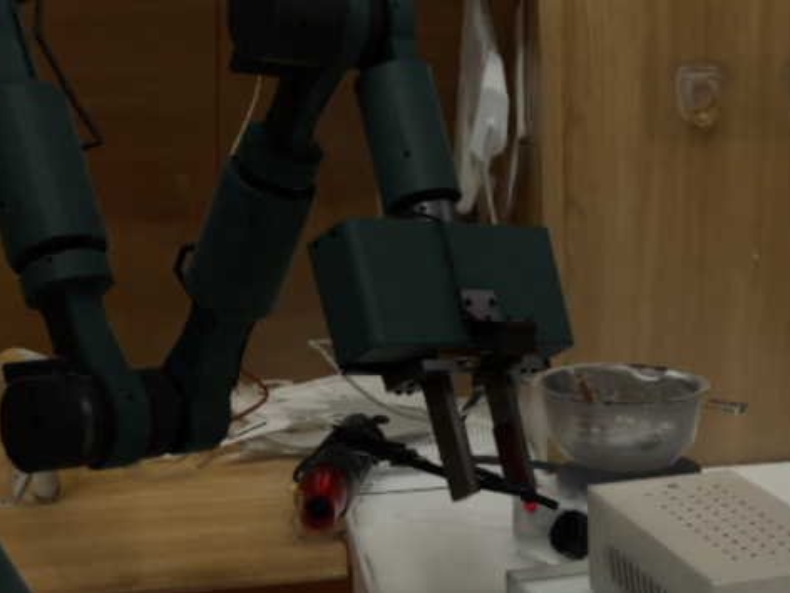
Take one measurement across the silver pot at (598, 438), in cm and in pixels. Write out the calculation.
True span ~ 10.5 cm
Edge pixels: (546, 417), (697, 417)
Span in pixels = 697 - 546 = 151 px
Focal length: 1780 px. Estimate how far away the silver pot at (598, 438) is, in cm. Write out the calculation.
Distance = focal length * true span / span in pixels = 1780 * 10.5 / 151 = 123.8 cm
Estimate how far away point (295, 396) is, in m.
1.580
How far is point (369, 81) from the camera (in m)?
1.028
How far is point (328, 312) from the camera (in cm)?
97.3
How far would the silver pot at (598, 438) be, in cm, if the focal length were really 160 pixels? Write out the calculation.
Distance = focal length * true span / span in pixels = 160 * 10.5 / 151 = 11.1 cm
